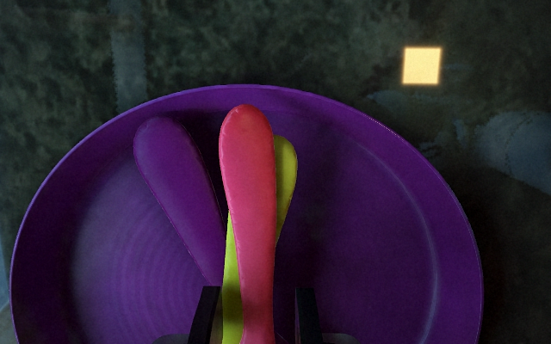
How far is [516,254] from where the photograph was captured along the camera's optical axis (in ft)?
0.691

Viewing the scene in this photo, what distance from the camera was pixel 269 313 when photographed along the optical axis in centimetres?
18.8

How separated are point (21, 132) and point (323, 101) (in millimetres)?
120

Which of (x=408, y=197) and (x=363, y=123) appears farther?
(x=408, y=197)

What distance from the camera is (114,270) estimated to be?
209 mm

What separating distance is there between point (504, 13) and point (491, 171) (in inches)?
2.42

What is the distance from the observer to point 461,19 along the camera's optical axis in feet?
0.602

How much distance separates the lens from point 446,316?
208 millimetres

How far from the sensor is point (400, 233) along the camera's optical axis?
0.204 meters

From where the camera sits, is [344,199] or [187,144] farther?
[344,199]

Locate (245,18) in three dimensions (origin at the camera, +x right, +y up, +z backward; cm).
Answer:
(-1.1, 5.7, -18.3)

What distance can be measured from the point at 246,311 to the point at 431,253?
0.267ft

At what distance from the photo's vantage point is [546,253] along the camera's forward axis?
21.1cm

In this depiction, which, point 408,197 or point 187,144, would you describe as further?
point 408,197

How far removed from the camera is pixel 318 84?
0.623 ft

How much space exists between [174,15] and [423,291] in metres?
0.153

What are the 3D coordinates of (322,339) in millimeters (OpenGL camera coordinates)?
(14, -51, -150)

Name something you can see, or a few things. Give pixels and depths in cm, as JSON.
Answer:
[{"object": "plastic knife", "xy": [259, 213], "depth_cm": 17.2}, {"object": "purple utensil", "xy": [177, 186], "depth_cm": 18.2}]
